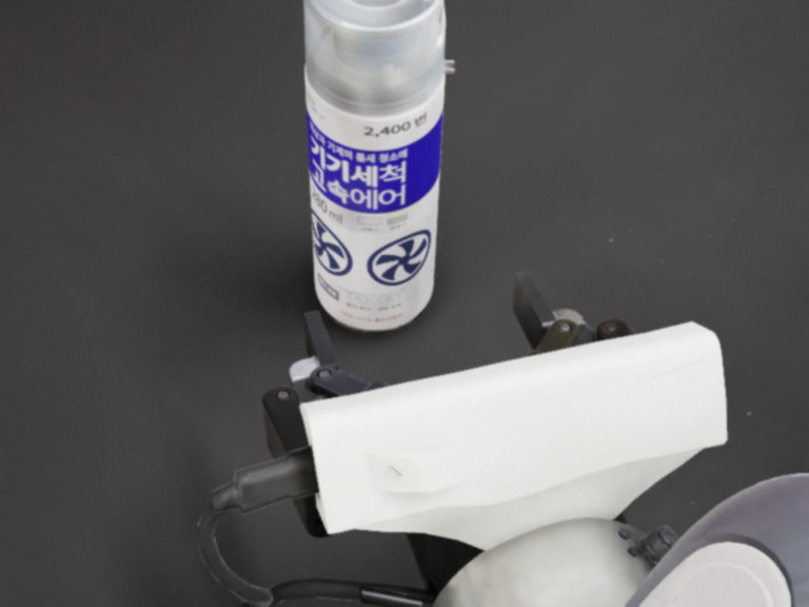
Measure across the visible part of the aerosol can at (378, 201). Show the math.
Real size ≈ 5.9 cm
Opposite edges: (310, 198), (437, 205)
Apparent size = √((437 − 310)² + (205 − 198)²) = 127 px
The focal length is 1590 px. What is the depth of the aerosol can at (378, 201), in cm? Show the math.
Distance from the camera = focal length × real size ÷ apparent size = 1590 × 5.9 ÷ 127 = 73.9 cm
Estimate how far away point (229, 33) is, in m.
0.913
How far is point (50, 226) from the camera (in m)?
0.829
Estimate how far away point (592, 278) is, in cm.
81.6
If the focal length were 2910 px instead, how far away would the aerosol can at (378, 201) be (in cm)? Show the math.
Distance from the camera = focal length × real size ÷ apparent size = 2910 × 5.9 ÷ 127 = 135.2 cm
